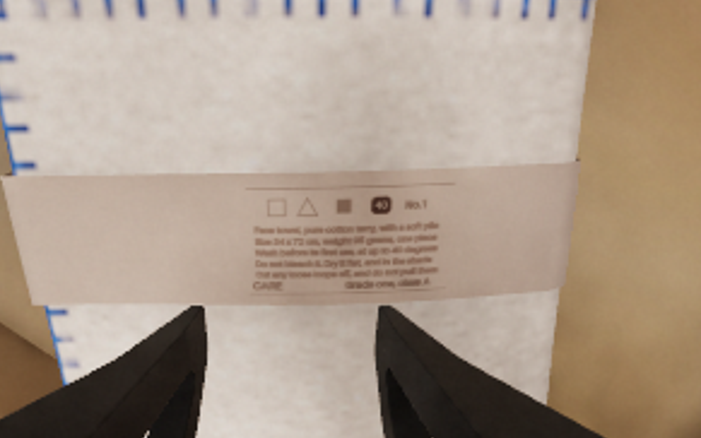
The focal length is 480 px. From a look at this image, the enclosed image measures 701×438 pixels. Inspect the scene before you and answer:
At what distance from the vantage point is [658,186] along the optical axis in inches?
9.64

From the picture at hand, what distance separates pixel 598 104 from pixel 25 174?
23.0cm

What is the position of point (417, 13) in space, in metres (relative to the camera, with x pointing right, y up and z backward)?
(0.017, 0.054, -0.129)

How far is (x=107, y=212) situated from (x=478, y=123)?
110mm

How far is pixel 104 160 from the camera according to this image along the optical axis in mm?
132

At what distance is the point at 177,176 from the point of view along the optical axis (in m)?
0.134

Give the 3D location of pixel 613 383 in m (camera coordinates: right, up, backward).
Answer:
(0.144, -0.092, -0.279)

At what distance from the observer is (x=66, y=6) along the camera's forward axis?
0.119 metres

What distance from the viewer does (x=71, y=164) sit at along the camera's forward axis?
5.18 inches

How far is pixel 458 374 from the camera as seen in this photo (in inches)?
2.88

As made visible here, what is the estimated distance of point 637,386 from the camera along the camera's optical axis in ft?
0.922

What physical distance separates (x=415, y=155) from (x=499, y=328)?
0.214 feet

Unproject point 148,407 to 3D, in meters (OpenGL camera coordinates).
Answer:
(-0.031, -0.028, -0.070)

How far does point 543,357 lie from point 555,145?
0.071 m

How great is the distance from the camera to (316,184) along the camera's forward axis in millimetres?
137

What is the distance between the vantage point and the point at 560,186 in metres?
0.151
